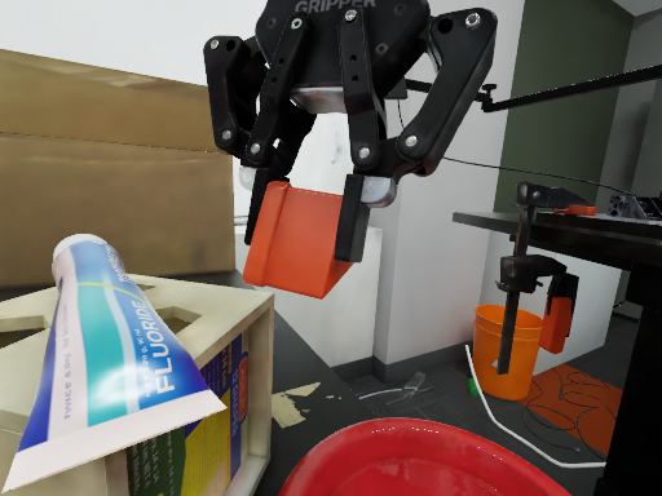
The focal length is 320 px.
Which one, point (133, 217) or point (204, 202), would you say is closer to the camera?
point (133, 217)

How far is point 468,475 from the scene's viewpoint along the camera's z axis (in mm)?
212

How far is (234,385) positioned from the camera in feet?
0.71

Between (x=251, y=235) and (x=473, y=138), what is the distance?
1.68 m

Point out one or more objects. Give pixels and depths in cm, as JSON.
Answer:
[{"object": "red triangular block", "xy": [307, 247], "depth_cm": 14.0}, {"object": "toothpaste tube", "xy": [131, 351], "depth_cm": 11.0}]

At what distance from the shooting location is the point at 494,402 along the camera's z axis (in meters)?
1.51

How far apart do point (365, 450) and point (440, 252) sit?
4.907ft

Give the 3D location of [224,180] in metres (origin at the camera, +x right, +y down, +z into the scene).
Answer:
(-0.235, -0.150, 0.714)

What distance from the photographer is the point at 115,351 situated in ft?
0.35

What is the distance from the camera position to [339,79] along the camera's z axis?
140 mm

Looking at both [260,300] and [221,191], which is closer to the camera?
[260,300]

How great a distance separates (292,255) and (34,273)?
69.9 centimetres

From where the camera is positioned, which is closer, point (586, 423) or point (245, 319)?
point (245, 319)

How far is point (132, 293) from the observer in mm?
143

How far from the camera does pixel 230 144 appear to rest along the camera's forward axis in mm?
156

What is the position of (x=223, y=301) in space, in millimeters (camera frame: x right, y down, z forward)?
(-69, 34, 208)

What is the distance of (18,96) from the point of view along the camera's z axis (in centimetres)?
52.9

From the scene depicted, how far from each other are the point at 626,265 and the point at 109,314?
1.521ft
